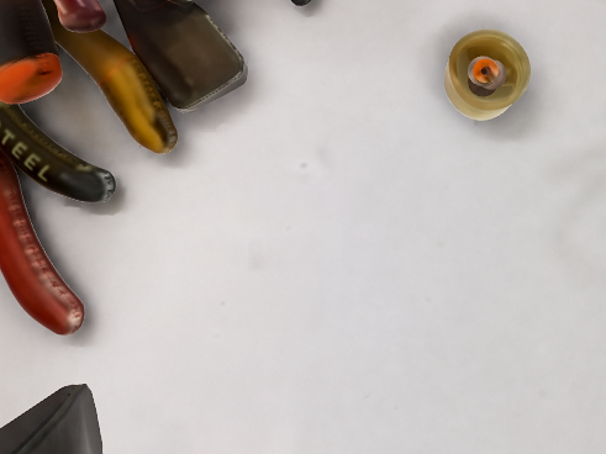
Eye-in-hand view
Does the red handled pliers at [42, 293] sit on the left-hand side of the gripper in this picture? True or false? true
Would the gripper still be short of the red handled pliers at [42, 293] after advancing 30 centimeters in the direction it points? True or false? false
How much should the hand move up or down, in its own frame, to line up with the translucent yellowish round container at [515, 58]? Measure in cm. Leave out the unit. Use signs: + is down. 1.2
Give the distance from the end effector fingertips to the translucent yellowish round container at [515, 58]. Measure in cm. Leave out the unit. 20.2
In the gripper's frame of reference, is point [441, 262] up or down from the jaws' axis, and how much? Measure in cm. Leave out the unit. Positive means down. 8.3
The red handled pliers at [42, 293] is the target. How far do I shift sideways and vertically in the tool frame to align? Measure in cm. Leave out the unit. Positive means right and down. [-11.6, 8.2]
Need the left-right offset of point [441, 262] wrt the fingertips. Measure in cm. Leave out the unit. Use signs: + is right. 2.7
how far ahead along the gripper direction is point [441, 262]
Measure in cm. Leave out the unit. 16.5
